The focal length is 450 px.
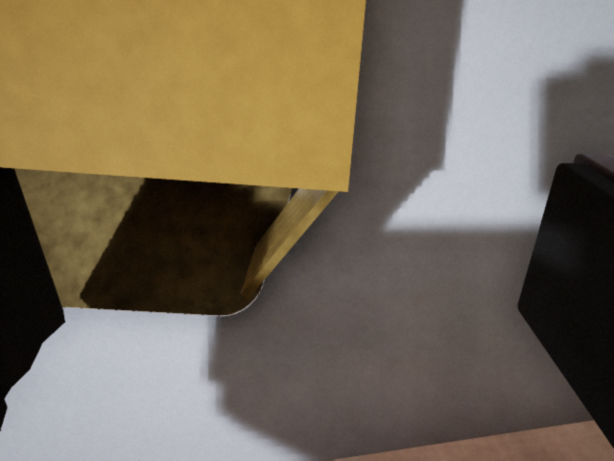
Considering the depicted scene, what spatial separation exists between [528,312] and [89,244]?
7.7 centimetres

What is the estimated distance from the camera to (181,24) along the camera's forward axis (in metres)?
0.050

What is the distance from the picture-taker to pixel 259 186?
0.090m

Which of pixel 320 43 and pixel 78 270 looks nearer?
pixel 320 43

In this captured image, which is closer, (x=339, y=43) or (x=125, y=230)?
(x=339, y=43)

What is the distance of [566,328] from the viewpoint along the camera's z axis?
2.38 inches

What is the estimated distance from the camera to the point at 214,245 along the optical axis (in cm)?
8.6

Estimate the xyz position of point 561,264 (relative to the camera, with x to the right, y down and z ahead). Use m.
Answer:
(0.034, 0.005, 0.061)

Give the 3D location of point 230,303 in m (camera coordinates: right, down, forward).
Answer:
(-0.014, 0.013, 0.083)

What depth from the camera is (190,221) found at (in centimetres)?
8.7

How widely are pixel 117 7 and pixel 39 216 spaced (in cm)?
5.1

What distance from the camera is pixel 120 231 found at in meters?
0.085

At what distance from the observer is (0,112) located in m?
0.051

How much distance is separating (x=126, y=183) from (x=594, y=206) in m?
0.077

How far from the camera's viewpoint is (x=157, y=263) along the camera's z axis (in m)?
0.084

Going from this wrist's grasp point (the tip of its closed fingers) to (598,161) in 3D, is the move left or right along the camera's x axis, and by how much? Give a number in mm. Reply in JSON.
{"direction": "right", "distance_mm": 40}

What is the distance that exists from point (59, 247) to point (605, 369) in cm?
8.7

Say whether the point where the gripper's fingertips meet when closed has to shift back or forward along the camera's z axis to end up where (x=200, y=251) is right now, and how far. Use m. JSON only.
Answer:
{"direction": "forward", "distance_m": 0.018}

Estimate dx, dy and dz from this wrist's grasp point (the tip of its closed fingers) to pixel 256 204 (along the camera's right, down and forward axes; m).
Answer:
(-0.008, -0.007, 0.021)

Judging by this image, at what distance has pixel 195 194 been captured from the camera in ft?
0.290

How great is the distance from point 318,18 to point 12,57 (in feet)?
0.111

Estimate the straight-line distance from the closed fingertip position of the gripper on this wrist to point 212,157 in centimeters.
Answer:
2.0

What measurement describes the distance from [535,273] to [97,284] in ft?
0.242

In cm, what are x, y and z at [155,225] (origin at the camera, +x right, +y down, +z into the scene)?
(-2.9, -0.1, 8.6)

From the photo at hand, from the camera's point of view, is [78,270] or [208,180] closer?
[208,180]
